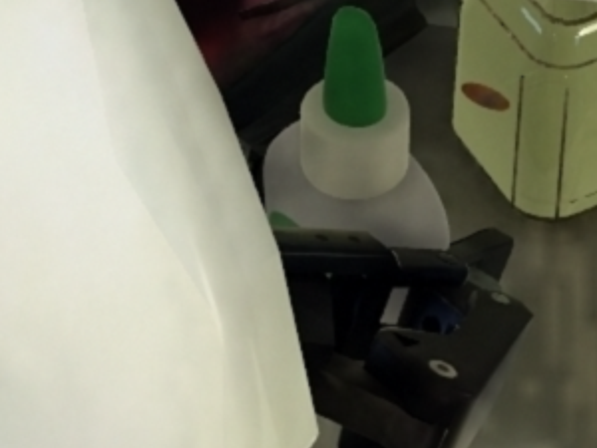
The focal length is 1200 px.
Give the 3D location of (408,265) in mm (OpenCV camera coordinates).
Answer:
(25, 9, 271)

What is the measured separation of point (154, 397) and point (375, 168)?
0.159 metres

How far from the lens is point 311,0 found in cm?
41.5

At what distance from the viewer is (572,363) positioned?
15.27 inches

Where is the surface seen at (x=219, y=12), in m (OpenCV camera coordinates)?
(-0.028, -0.076, 0.432)

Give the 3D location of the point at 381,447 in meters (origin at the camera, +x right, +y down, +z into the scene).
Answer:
(0.016, 0.043, 0.233)

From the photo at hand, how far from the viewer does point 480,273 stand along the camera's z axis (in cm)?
29.6

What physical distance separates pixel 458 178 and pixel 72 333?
326 millimetres

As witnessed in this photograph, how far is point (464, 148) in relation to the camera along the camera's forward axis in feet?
1.496

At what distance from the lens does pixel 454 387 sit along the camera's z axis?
223 mm

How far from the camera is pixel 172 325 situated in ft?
0.423

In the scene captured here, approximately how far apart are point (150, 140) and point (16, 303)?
2.3 centimetres

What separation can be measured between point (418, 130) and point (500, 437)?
0.139 meters

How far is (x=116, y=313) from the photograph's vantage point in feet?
0.427

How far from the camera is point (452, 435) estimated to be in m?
0.226

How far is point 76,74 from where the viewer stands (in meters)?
0.131
